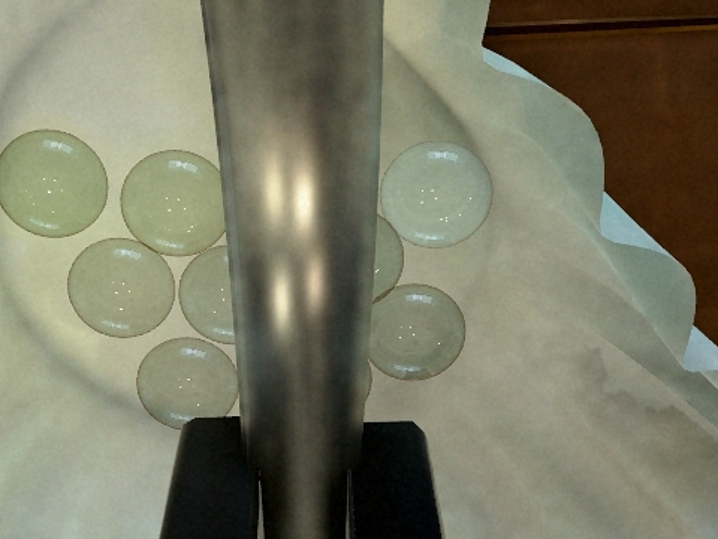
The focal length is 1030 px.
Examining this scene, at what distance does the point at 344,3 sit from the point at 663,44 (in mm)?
111

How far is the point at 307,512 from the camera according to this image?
0.253ft

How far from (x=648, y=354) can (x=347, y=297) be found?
0.102 m

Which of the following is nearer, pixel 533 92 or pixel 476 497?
pixel 533 92

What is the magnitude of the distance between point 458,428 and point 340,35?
12.6 cm

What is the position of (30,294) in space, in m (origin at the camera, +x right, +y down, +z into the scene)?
(-0.058, 0.004, 0.178)

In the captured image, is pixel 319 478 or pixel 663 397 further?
pixel 663 397

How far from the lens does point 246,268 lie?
0.224 ft

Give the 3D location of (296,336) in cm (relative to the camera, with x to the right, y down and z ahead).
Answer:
(-0.4, 0.5, 7.0)

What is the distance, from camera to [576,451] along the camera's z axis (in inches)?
6.70

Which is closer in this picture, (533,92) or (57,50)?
(533,92)

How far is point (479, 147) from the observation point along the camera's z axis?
0.166 meters

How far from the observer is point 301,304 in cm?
6.9

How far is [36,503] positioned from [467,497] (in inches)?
2.89

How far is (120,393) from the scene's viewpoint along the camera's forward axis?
188 mm

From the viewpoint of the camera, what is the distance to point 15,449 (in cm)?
17.3

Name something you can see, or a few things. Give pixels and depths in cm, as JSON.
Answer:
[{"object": "glass drop", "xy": [436, 202], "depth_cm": 16.1}]

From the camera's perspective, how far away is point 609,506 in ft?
0.544
